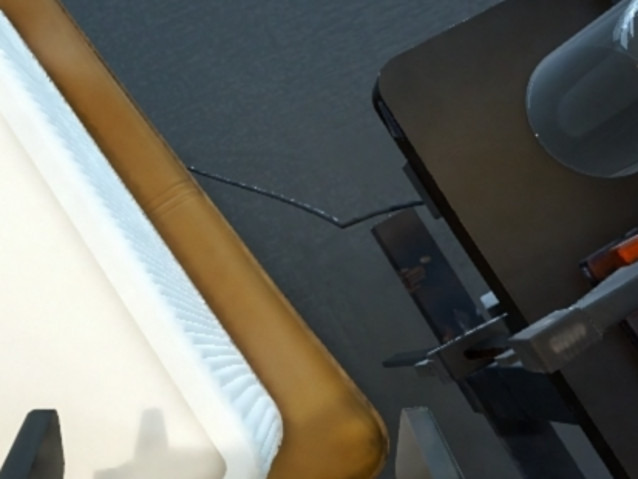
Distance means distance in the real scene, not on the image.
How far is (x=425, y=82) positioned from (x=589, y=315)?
0.476ft

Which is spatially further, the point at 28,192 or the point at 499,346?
the point at 499,346

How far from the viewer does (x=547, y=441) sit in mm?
964

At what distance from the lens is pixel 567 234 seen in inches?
13.51

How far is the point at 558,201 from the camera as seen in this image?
346mm

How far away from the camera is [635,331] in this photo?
1.076 feet

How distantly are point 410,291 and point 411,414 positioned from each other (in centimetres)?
84.6

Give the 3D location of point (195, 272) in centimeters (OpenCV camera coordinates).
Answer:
(-8.5, 2.3, 42.6)

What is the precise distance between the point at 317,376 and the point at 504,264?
0.448 ft

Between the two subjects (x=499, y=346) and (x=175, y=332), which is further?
(x=499, y=346)

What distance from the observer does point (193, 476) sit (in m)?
0.227

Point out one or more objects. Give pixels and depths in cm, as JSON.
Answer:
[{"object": "clear cylindrical container", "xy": [631, 87], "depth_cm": 28.9}]

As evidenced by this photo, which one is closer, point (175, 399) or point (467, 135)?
point (175, 399)

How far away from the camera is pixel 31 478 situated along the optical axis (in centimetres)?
12.8

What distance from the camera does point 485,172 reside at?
0.345 m

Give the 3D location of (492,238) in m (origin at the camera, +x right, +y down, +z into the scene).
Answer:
(0.086, 0.000, 0.338)

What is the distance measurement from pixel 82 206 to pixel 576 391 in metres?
0.248

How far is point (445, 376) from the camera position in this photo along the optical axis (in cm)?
37.7
